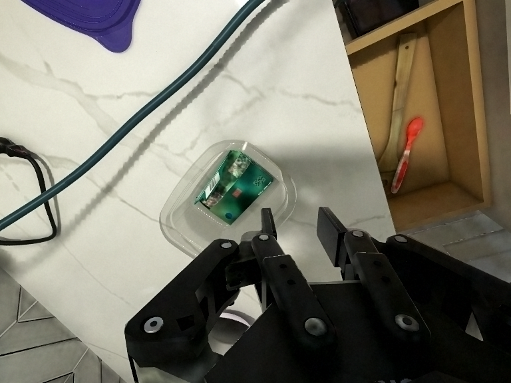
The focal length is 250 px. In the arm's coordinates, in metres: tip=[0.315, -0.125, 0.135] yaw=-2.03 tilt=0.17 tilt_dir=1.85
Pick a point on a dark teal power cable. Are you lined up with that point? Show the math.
Dark teal power cable: at (26, 208)
Where the gripper would land: (288, 151)
Error right in the image ≈ -0.259 m
Error up in the image ≈ -0.032 m
Image right, in the arm's axes = (cos(yaw), sin(yaw)) = (cos(-2.03), sin(-2.03)) = (-0.443, -0.896)
Image up, in the arm's axes = (-sin(yaw), cos(yaw)) = (0.896, -0.443)
Move = error right × image right + error up × image up = -0.259 × (-0.443, -0.896) + (-0.032) × (0.896, -0.443) = (0.086, 0.246) m
Target = tip + move = (0.315, -0.125) + (0.086, 0.246) = (0.401, 0.121) m
Distance to move = √(0.086² + 0.246²) = 0.261 m
Lined up (within 0.02 m)? 0.261 ≥ 0.02, so no
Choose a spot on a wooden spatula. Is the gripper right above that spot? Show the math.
Wooden spatula: at (402, 78)
Where the gripper would land: (288, 151)
Error right in the image ≈ 0.187 m
Error up in the image ≈ 0.073 m
Image right, in the arm's axes = (cos(yaw), sin(yaw)) = (cos(-2.03), sin(-2.03)) = (-0.443, -0.896)
Image up, in the arm's axes = (-sin(yaw), cos(yaw)) = (0.896, -0.443)
Move = error right × image right + error up × image up = 0.187 × (-0.443, -0.896) + 0.073 × (0.896, -0.443) = (-0.017, -0.200) m
Target = tip + move = (0.315, -0.125) + (-0.017, -0.200) = (0.298, -0.325) m
Distance to move = √((-0.017)² + (-0.200)²) = 0.201 m
Lined up (within 0.02 m)? 0.201 ≥ 0.02, so no
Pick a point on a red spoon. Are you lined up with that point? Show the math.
Red spoon: at (413, 126)
Where the gripper would land: (288, 151)
Error right in the image ≈ 0.226 m
Error up in the image ≈ -0.004 m
Image right, in the arm's axes = (cos(yaw), sin(yaw)) = (cos(-2.03), sin(-2.03)) = (-0.443, -0.896)
Image up, in the arm's axes = (-sin(yaw), cos(yaw)) = (0.896, -0.443)
Move = error right × image right + error up × image up = 0.226 × (-0.443, -0.896) + (-0.004) × (0.896, -0.443) = (-0.104, -0.201) m
Target = tip + move = (0.315, -0.125) + (-0.104, -0.201) = (0.211, -0.326) m
Distance to move = √((-0.104)² + (-0.201)²) = 0.226 m
Lined up (within 0.02 m)? 0.226 ≥ 0.02, so no
